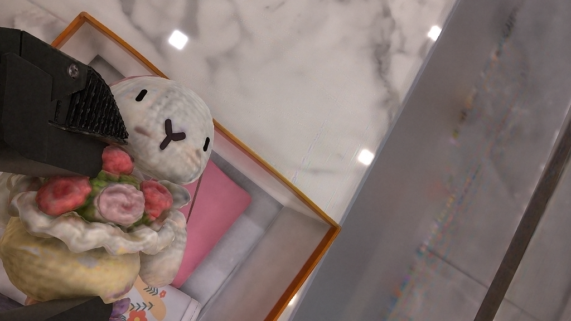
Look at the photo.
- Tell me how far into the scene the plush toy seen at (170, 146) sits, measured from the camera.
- That's 0.193 m.
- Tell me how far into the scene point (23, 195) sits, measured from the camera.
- That's 0.148 m.
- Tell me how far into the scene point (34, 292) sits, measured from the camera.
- That's 0.158 m.
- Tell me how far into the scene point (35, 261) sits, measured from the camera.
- That's 0.154 m.
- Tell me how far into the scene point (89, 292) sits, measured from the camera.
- That's 0.162 m.
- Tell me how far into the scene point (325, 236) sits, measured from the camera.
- That's 0.302 m.
